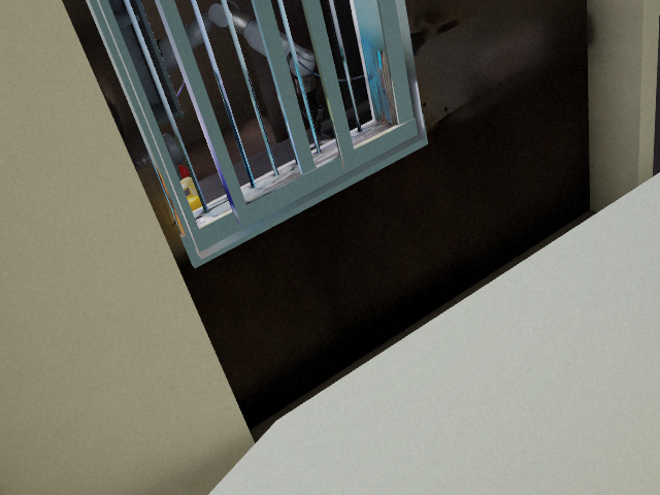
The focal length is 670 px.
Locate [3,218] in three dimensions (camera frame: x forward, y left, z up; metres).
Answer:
(1.618, 0.787, 0.071)

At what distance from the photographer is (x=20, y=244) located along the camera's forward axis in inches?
65.43

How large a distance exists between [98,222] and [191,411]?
728 mm

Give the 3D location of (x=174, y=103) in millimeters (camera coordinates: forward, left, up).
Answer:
(2009, 465, 431)

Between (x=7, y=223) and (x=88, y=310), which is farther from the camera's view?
(x=88, y=310)

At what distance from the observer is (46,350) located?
5.912ft

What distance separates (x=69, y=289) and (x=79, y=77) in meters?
0.552

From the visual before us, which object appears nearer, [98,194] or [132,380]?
[98,194]

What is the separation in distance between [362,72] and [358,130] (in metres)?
1.469

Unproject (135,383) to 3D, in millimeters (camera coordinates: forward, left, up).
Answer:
(1990, 577, -402)

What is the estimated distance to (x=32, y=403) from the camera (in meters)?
1.837

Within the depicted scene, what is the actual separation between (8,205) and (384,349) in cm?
169.3

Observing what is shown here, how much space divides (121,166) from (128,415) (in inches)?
30.45

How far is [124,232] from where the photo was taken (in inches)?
70.71

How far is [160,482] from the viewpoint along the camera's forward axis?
2180mm

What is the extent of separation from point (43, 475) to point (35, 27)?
124.5 centimetres

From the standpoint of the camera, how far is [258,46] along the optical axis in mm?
2506

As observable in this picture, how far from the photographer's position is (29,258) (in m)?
1.686

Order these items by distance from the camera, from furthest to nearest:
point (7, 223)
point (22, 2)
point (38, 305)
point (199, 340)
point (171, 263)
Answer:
1. point (199, 340)
2. point (171, 263)
3. point (38, 305)
4. point (7, 223)
5. point (22, 2)

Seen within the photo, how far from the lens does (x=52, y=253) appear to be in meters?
1.712

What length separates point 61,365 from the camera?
6.040 ft

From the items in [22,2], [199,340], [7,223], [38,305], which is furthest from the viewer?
[199,340]
